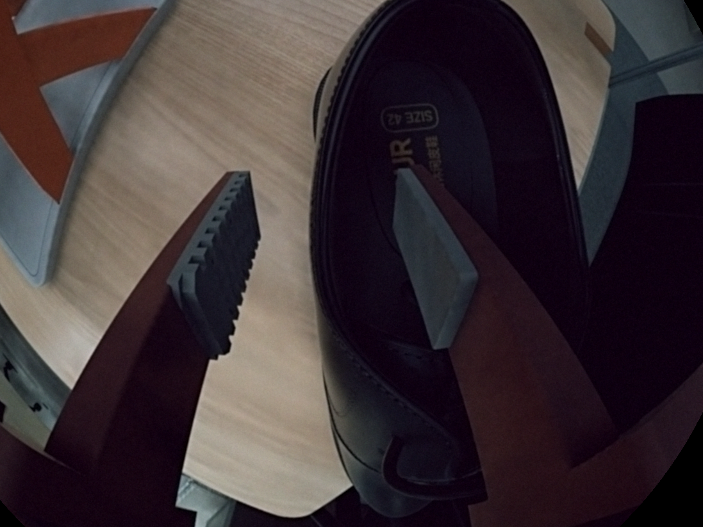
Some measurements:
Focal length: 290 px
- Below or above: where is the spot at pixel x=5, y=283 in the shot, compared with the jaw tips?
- The spot at pixel x=5, y=283 appears below the jaw tips in the shot.
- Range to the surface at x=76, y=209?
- Roughly 152 millimeters.
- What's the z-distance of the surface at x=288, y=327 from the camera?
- Looks like 156 millimeters.
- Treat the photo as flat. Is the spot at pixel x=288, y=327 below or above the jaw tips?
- In the photo, the spot at pixel x=288, y=327 is below the jaw tips.
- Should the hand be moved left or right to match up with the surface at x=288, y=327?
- Hmm, left.
